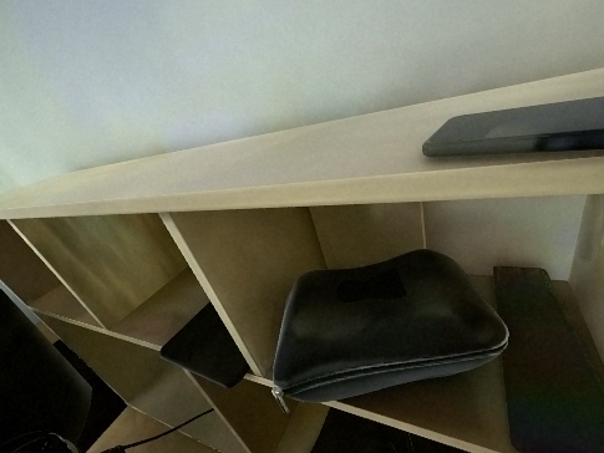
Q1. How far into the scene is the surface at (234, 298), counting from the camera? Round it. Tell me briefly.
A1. Estimated at 34cm.

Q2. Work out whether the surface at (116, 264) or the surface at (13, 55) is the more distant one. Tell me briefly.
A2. The surface at (13, 55) is deeper.

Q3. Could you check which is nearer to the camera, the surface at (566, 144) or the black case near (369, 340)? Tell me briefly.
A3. Closer: the surface at (566, 144)

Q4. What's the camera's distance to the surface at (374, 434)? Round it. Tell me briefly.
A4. 68cm.

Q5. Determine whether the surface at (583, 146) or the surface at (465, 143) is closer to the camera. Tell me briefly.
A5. Looks like the surface at (583, 146).

